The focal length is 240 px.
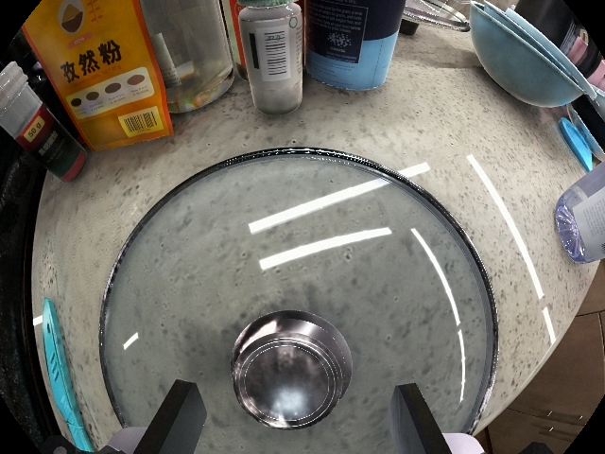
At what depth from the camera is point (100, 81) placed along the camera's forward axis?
110mm

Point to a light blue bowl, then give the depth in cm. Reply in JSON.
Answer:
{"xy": [487, 32], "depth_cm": 15.9}

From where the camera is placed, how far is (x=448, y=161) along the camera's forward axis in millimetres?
163

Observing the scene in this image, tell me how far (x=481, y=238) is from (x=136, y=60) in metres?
0.277

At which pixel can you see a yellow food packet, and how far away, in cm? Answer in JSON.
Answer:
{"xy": [125, 96], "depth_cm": 13.1}

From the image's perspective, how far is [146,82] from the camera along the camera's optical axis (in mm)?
128

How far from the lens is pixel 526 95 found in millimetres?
180

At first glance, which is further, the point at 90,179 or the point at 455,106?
the point at 455,106

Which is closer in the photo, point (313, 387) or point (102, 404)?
point (313, 387)

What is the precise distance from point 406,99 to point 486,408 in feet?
0.867

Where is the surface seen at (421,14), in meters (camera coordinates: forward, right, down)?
(0.176, 0.140, -0.250)

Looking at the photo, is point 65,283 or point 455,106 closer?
point 65,283

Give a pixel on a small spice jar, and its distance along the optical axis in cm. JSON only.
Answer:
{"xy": [50, 137], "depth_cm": 11.4}

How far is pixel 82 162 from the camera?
0.161 m

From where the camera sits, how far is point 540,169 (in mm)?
167

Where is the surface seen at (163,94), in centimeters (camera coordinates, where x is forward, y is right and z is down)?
(14.1, -10.7, -10.2)

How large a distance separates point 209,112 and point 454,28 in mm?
305

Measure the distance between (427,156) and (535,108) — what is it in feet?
1.036

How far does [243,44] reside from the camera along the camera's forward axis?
0.397 feet

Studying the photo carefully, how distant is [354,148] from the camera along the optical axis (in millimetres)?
165
